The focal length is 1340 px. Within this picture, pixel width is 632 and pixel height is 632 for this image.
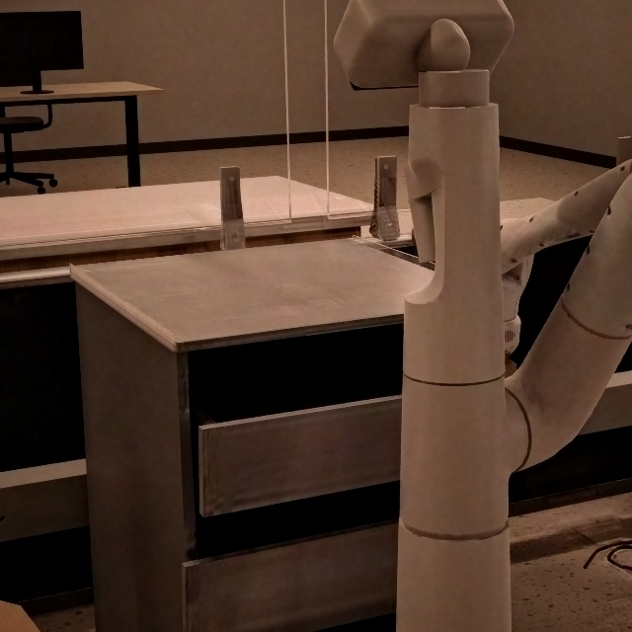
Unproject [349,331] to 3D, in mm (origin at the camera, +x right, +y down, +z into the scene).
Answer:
(67, 31, 2715)

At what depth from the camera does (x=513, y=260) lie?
2021 mm

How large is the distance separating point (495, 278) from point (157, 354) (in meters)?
0.636

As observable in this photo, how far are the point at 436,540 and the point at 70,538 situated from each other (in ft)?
4.304

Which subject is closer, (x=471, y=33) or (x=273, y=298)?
(x=471, y=33)

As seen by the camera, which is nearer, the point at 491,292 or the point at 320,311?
the point at 491,292

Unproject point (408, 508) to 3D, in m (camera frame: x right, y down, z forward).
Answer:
(0.127, 0.265, 1.850)

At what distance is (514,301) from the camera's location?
2.086 meters

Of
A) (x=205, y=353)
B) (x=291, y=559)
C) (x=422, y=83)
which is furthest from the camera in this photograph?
(x=205, y=353)

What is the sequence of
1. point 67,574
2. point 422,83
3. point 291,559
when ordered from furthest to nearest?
point 67,574, point 291,559, point 422,83

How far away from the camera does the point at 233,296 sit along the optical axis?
7.685 feet

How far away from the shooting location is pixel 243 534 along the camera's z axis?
2.549 m

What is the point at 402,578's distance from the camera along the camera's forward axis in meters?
1.883

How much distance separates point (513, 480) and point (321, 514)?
913mm

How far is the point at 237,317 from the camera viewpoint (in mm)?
2200

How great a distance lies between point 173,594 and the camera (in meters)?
2.242

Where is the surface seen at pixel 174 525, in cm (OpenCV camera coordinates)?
(-23.1, 34.3, 219.2)

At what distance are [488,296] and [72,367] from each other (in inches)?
51.51

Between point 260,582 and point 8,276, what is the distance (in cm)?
92.5

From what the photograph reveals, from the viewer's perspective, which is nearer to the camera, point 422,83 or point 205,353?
point 422,83

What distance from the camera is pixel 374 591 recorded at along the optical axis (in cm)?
230.8

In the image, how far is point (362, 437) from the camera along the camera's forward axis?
213.2 cm

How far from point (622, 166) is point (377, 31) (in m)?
0.418
